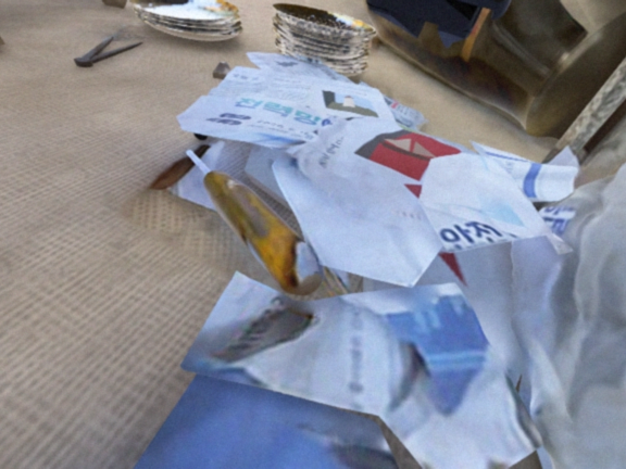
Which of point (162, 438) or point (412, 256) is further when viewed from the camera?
point (412, 256)

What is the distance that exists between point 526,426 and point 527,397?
81mm

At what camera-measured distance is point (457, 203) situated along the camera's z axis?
0.595 feet

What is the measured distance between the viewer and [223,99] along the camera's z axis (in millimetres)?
338

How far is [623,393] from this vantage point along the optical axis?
97 millimetres

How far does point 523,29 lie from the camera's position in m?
0.453

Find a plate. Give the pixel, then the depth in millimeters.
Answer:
(335, 24), 602 millimeters

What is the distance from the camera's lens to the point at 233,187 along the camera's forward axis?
213mm

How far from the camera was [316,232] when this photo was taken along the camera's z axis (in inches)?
6.77

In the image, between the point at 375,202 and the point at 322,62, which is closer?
the point at 375,202

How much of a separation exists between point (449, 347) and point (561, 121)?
0.650 m

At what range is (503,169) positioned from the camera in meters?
0.241

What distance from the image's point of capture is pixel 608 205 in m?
0.138

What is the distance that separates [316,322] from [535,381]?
0.143 metres

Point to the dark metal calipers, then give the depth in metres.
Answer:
(91,58), 0.472 metres

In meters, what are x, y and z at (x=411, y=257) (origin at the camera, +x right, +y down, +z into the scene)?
(0.062, 0.014, 0.157)

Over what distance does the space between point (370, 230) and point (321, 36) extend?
0.498 m

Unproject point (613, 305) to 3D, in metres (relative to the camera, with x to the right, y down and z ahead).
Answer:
(0.156, 0.037, 0.115)

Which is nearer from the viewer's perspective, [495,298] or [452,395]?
[452,395]
